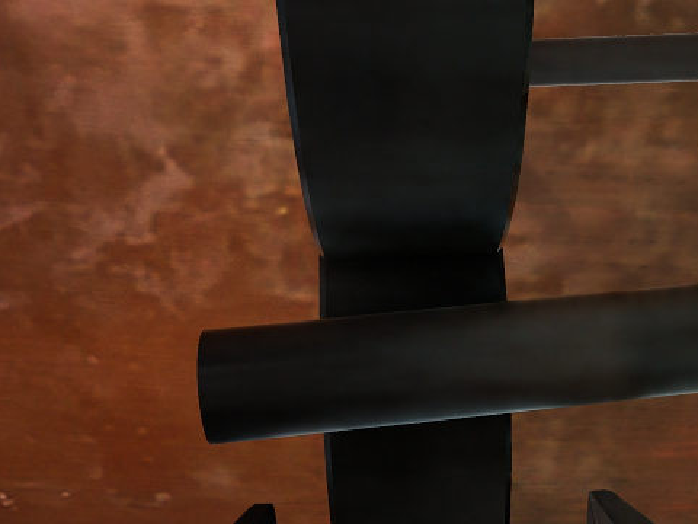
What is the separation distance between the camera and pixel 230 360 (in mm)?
65

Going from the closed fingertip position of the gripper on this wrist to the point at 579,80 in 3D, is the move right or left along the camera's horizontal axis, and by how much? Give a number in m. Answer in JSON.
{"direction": "right", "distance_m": 0.037}

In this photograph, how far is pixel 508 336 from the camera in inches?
2.56

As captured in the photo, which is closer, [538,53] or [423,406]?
[423,406]

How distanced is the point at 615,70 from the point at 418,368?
11.9cm

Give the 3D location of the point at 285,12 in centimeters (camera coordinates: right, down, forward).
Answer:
(-0.5, -2.1, 6.5)

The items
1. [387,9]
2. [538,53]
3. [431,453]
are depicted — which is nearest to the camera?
[387,9]

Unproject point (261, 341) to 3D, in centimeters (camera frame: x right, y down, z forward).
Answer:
(-0.7, 0.7, 6.6)

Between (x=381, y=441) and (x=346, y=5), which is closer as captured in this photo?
(x=346, y=5)

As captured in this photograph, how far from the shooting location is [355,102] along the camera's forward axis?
6.9cm

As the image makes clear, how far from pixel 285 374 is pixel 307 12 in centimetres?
3.0

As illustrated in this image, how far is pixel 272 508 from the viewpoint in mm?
109

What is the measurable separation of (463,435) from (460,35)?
0.151 feet

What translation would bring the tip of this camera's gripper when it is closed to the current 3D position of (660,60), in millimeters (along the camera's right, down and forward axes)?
(53, -81, 47)

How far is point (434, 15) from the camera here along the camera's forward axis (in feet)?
0.213

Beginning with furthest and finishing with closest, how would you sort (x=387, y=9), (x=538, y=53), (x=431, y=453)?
(x=538, y=53) > (x=431, y=453) > (x=387, y=9)

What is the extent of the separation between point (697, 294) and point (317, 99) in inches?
1.50

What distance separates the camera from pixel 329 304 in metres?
0.090

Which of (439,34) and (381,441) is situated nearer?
(439,34)

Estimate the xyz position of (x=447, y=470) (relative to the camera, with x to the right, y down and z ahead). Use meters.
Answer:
(0.012, 0.025, 0.090)

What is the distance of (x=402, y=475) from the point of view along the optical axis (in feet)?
0.297

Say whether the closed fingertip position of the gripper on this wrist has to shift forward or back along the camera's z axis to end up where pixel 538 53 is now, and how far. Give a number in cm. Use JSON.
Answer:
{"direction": "forward", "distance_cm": 4.9}

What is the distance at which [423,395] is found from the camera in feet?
0.212

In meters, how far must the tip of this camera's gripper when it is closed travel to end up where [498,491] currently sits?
0.024

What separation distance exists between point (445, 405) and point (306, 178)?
0.026 metres

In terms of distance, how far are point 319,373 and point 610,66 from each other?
0.122 metres

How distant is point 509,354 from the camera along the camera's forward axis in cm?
6.4
